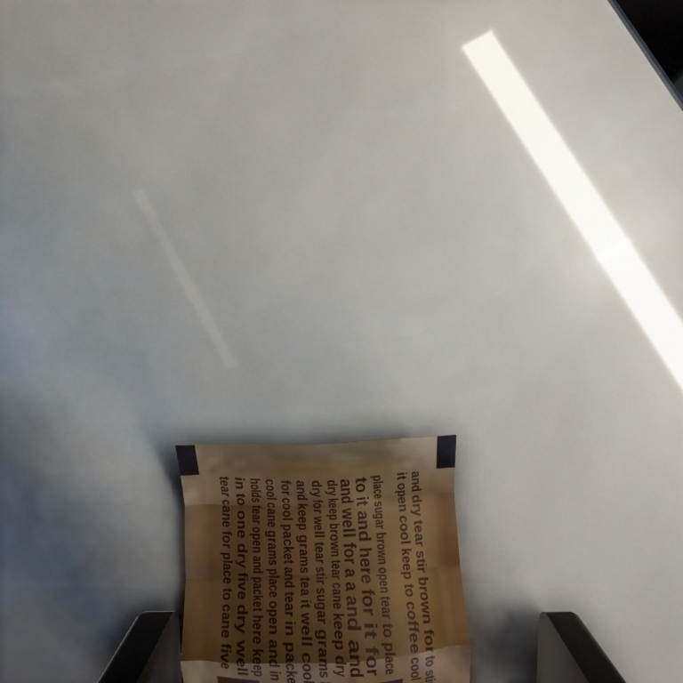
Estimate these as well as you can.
Question: How far off is the spot at pixel (143, 110) from whoever took this picture (millimetres)?
Answer: 127 millimetres.

Question: Checking: how far is the spot at pixel (225, 280) from my camera right now (millimetres)?
Answer: 123 millimetres.

Question: please estimate depth for the spot at pixel (636, 148)
I need it in millimetres.
Answer: 128 millimetres.

Question: distance camera the spot at pixel (548, 388)
I need it in millimetres.
Answer: 121 millimetres.

Question: The spot at pixel (670, 616) and the spot at pixel (548, 388): distance (millimetres)?
Answer: 49 millimetres.

